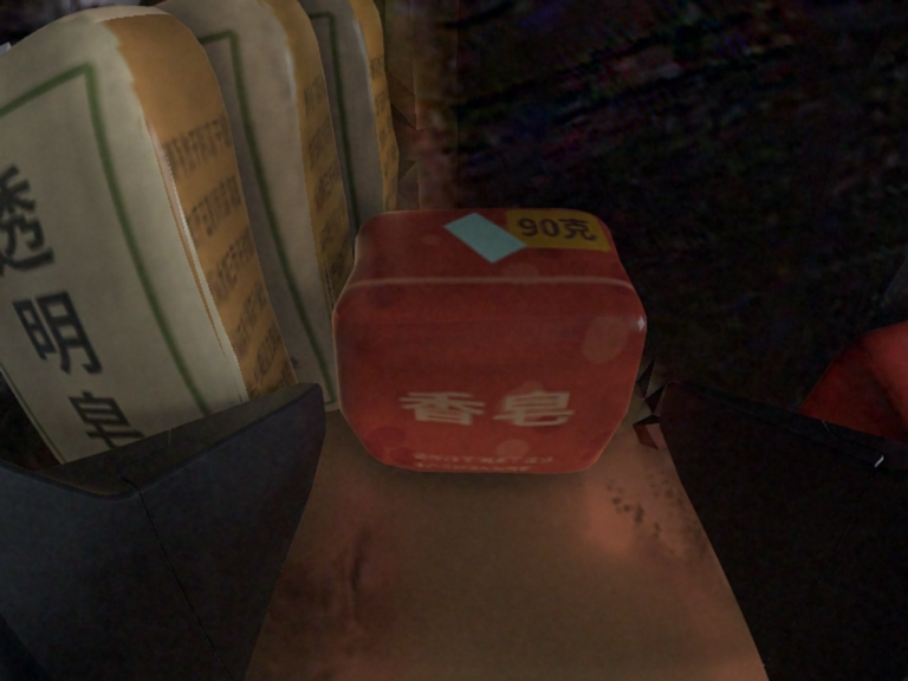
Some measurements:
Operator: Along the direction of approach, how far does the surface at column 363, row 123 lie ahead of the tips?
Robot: 1.7 in
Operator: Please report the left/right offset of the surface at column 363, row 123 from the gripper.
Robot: Left 1.3 in
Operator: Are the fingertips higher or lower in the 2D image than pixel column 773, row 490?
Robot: Higher
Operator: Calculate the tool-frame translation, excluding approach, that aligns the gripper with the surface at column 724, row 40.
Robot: Right 2.2 in, then up 3.3 in
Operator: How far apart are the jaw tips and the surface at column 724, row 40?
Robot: 4.0 in
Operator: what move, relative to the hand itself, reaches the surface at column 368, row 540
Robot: Left 1.2 in, then down 1.7 in, then forward 0.4 in
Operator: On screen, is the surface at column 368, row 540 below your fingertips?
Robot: Yes
